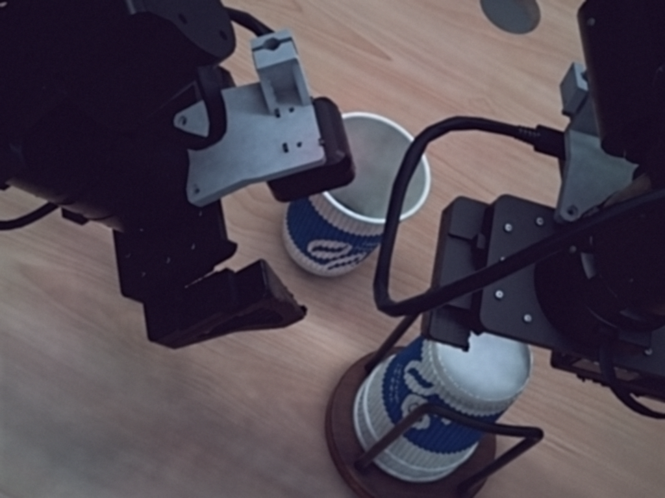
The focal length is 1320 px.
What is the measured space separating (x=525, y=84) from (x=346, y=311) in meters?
0.25

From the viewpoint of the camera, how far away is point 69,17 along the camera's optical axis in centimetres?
52.5

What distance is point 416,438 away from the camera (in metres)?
0.74

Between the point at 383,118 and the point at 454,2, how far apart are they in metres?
0.23

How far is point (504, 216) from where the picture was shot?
0.59 meters

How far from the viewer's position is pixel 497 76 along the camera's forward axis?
962 mm

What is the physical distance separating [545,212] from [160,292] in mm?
189

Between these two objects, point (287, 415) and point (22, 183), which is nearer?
point (22, 183)

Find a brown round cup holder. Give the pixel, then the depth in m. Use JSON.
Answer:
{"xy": [339, 429], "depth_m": 0.778}

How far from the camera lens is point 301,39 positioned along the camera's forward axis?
0.92 meters

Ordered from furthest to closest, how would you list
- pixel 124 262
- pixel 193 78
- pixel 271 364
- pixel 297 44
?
1. pixel 297 44
2. pixel 271 364
3. pixel 124 262
4. pixel 193 78

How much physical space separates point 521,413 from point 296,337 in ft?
0.50

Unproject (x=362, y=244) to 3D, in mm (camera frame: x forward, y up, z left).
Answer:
(791, 3, -18)

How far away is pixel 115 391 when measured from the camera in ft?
2.49

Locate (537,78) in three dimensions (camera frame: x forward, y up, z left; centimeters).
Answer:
(97.4, 12.6, -15.1)

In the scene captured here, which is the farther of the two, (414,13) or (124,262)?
(414,13)

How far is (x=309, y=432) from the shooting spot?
786mm

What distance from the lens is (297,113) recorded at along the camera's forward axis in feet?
2.02
